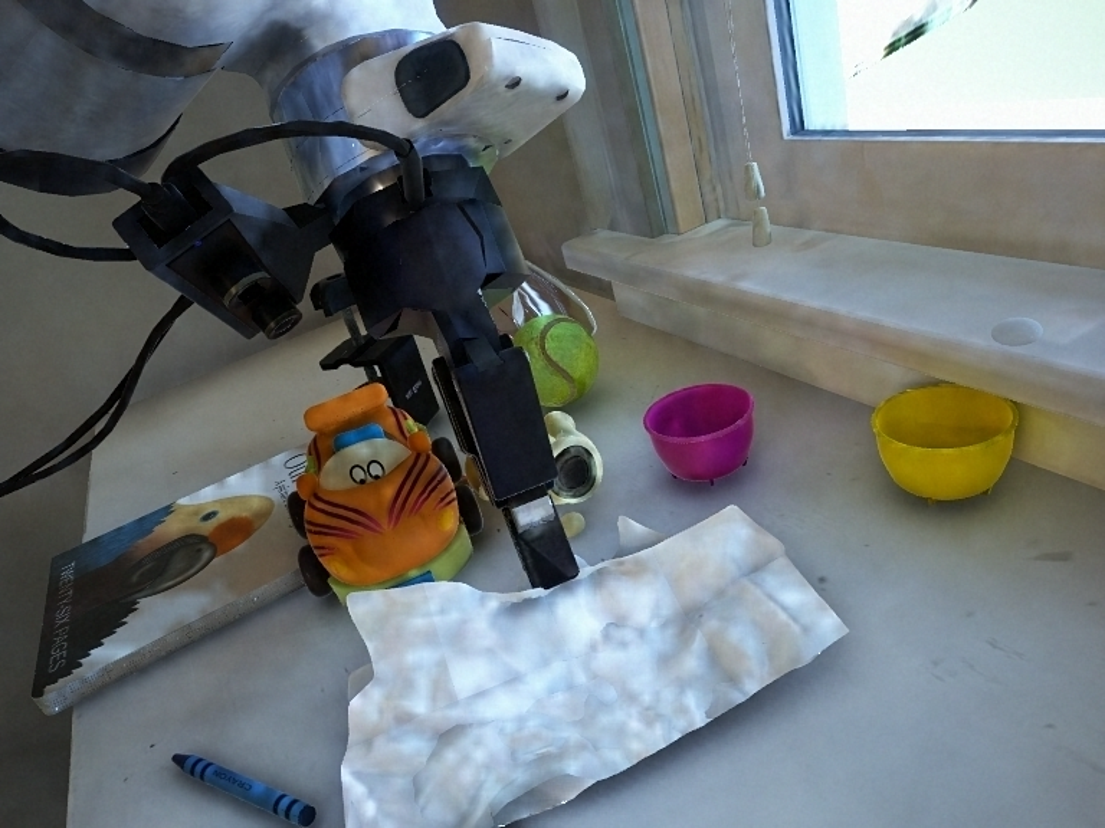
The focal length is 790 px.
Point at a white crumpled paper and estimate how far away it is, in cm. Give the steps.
Pixel: (651, 618)
Opposite edges: (349, 731), (819, 597)
Span in the image = √((819 - 349)² + (731 - 597)²) = 489 px
Actual span ≈ 18.7 cm
Distance from the camera = focal length × actual span / span in the image = 790 × 18.7 / 489 = 30.2 cm
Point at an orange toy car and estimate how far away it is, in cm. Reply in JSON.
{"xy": [396, 496], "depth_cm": 39.4}
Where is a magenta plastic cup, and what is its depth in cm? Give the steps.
Pixel: (714, 430)
Opposite edges: (649, 434), (753, 434)
Span in the image = 753 - 649 = 104 px
Actual span ≈ 5.5 cm
Distance from the camera = focal length × actual span / span in the image = 790 × 5.5 / 104 = 41.8 cm
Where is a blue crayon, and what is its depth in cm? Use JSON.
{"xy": [219, 781], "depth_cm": 32.0}
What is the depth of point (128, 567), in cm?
48.7
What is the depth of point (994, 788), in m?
0.244
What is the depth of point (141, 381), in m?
0.820
